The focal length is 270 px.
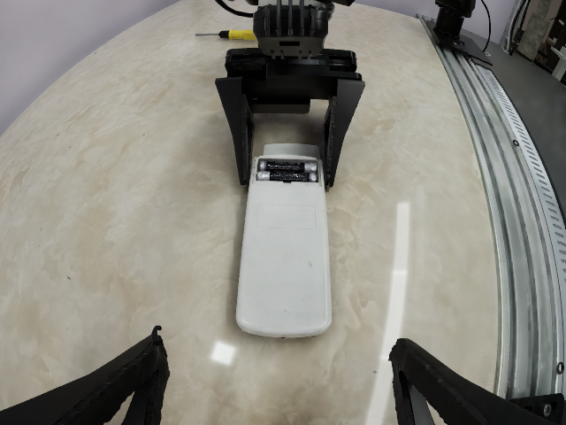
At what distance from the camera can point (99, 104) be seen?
0.944 ft

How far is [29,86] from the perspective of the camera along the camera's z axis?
1.100ft

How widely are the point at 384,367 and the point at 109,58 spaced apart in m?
0.59

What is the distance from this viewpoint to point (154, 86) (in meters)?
0.30

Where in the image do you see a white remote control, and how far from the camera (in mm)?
(286, 253), 159 mm

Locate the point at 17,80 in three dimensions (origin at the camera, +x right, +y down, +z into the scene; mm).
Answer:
(-516, -257, 300)

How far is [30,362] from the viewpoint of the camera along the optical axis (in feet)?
0.39

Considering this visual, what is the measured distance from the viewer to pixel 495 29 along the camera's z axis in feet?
1.72

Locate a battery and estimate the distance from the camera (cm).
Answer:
(286, 175), 19.5 cm

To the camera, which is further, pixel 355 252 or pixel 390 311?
pixel 355 252

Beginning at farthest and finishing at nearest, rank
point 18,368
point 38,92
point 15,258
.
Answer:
point 38,92 > point 15,258 > point 18,368

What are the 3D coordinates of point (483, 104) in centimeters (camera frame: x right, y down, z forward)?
(30.2, -16.3, 31.0)

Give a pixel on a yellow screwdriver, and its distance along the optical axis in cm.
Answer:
[243,34], 36.8 cm

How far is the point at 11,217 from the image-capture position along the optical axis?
0.622 ft

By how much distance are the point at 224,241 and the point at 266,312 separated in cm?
6.4

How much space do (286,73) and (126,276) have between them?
183 mm

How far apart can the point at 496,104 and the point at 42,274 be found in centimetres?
60.5

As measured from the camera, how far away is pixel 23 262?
0.16m

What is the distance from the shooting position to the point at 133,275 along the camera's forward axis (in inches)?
6.59
